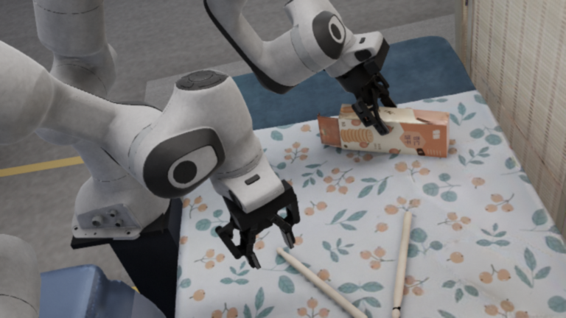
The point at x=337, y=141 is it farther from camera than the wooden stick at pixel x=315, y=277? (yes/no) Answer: Yes.
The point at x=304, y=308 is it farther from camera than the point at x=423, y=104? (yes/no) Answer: No.
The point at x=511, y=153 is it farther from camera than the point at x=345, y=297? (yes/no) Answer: Yes.
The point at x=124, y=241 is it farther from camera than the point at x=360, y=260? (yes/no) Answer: Yes.
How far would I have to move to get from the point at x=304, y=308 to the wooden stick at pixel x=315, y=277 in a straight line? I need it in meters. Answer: 0.060
